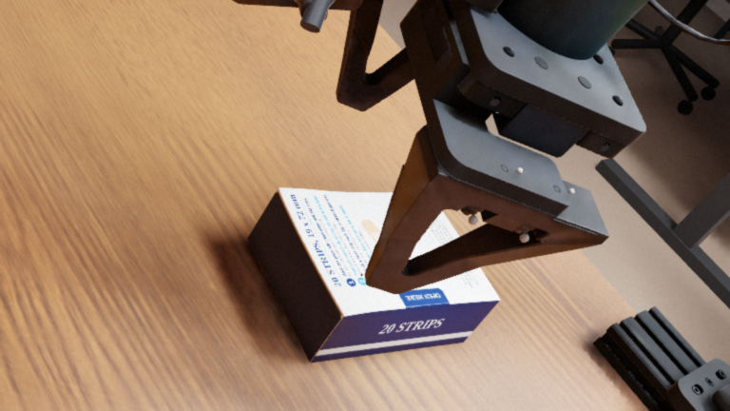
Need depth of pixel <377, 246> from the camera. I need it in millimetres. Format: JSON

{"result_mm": 293}

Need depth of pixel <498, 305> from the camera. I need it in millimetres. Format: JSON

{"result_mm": 520}

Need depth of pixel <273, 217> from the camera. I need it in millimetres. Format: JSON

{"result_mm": 433}

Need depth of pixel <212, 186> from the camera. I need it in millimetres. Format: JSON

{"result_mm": 468}

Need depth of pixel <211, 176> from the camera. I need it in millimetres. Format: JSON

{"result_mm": 474}

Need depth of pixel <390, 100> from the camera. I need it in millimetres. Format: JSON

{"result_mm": 639}

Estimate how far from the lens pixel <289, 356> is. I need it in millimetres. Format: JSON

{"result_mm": 407}

